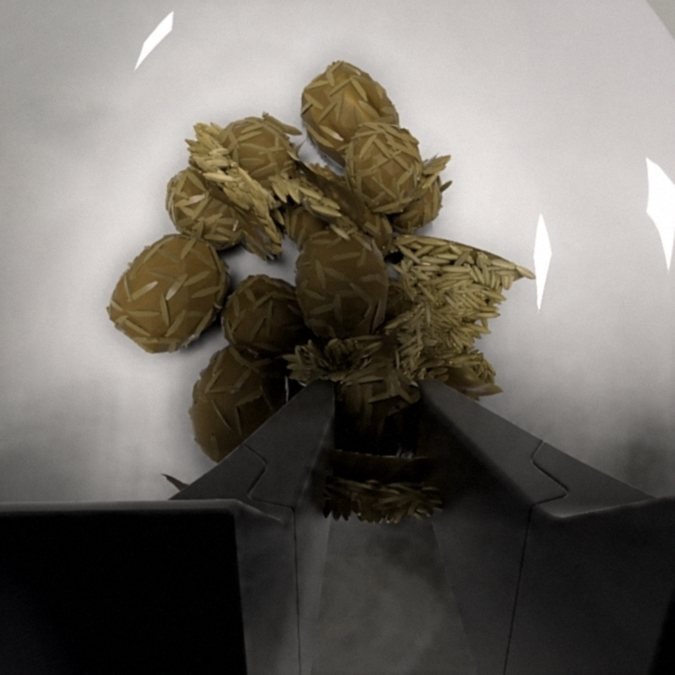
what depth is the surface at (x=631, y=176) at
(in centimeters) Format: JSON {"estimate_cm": 16.0}
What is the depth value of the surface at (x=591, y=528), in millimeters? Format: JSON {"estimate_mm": 50}
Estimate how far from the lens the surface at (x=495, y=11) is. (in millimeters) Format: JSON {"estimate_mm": 147}
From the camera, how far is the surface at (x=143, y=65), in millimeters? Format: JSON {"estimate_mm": 129}
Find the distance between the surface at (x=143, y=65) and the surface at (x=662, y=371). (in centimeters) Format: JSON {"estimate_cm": 15.5}
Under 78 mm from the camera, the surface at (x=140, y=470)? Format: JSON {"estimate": false}
